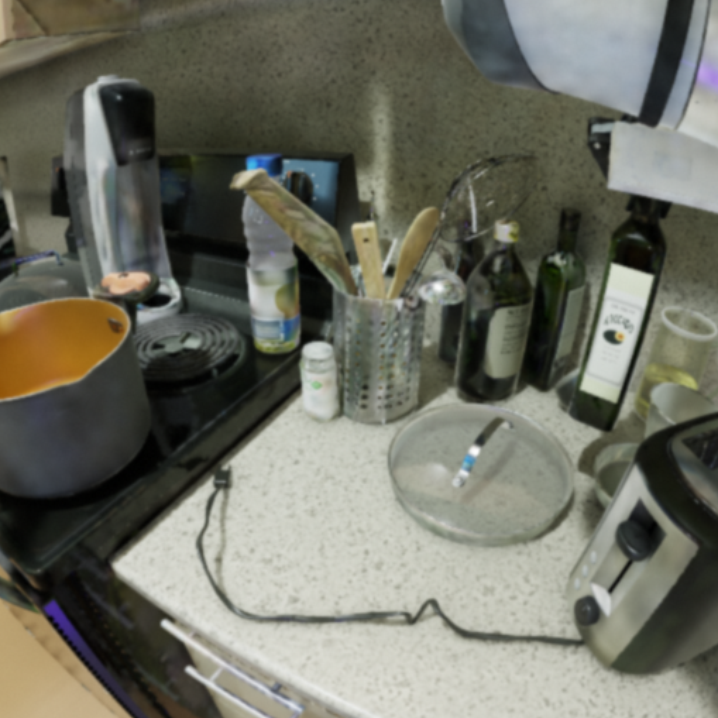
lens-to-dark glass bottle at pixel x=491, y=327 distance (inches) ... 26
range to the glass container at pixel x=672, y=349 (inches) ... 24
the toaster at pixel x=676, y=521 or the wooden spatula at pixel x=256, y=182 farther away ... wooden spatula
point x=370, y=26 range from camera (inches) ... 26
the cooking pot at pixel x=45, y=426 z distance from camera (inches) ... 15
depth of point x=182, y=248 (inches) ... 36
